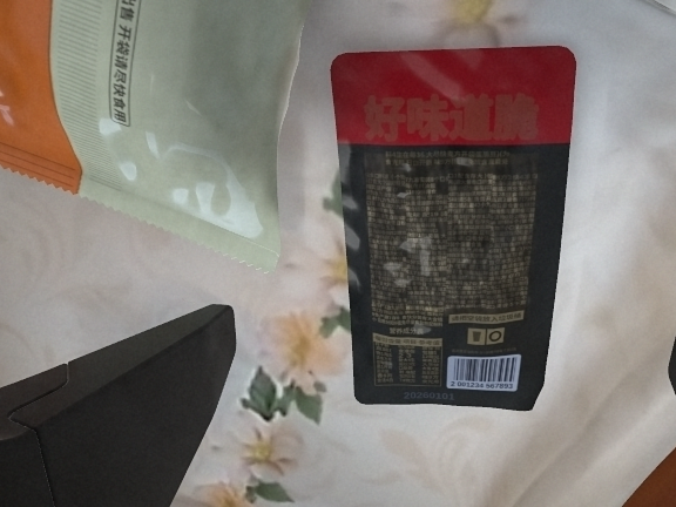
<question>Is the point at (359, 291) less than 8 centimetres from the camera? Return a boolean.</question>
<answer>false</answer>
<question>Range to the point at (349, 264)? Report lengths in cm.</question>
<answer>I'd estimate 20.4 centimetres.</answer>
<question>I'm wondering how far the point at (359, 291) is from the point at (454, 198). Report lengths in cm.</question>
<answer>It comes to 5.0 centimetres.</answer>
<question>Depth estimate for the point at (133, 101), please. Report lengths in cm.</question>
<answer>The point at (133, 101) sits about 15.1 centimetres away.</answer>
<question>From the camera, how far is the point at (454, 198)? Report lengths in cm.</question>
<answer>Approximately 18.5 centimetres.</answer>
